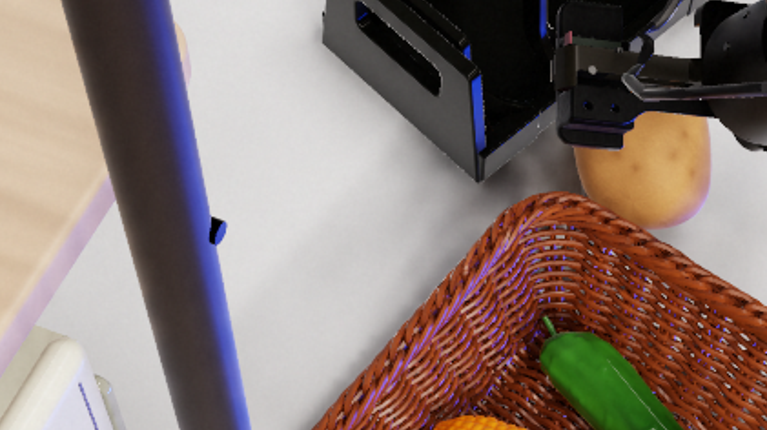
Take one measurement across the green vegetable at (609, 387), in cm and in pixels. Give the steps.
Real span ≈ 3.1 cm
Opposite edges: (580, 415), (632, 366)
Span in the image = √((632 - 580)² + (415 - 366)²) = 71 px
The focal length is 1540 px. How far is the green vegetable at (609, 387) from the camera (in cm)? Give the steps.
Distance from the camera = focal length × real span / span in the image = 1540 × 3.1 / 71 = 67.2 cm
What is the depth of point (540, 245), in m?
0.683
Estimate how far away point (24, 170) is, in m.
0.366
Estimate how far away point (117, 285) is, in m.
0.714
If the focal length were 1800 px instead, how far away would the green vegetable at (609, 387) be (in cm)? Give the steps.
Distance from the camera = focal length × real span / span in the image = 1800 × 3.1 / 71 = 78.6 cm
